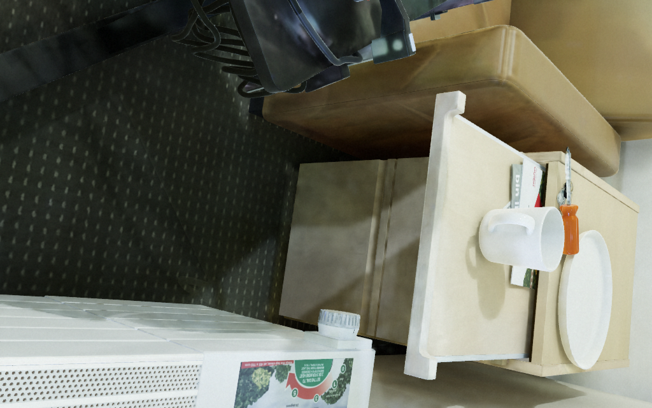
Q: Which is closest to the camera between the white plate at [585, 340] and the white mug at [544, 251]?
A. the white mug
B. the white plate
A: A.
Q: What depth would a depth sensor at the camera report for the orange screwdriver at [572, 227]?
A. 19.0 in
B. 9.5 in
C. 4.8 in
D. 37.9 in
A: D.
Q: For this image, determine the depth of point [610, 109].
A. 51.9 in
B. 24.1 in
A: A.
